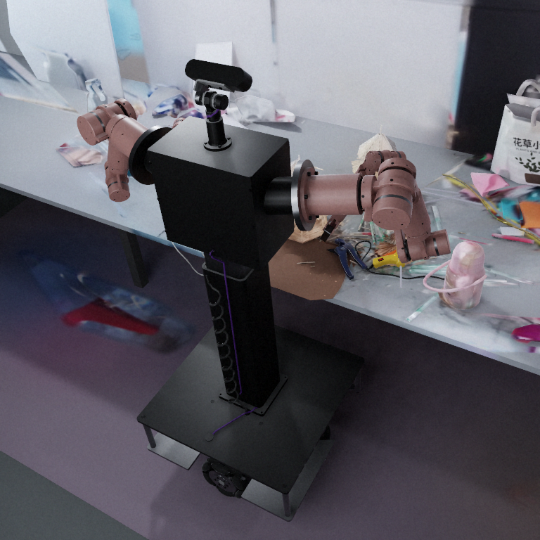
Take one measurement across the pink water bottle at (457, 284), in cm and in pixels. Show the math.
Real span ≈ 16.9 cm
Edges: (426, 275), (481, 291)
Span in pixels = √((481 − 426)² + (291 − 275)²) = 57 px
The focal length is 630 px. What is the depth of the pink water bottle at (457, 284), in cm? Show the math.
Depth = focal length × real span ÷ span in pixels = 630 × 16.9 ÷ 57 = 186.8 cm
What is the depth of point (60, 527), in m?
2.156
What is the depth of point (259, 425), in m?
2.017
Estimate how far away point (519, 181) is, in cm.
240.4
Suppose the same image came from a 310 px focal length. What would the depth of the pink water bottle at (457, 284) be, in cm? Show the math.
Depth = focal length × real span ÷ span in pixels = 310 × 16.9 ÷ 57 = 91.9 cm
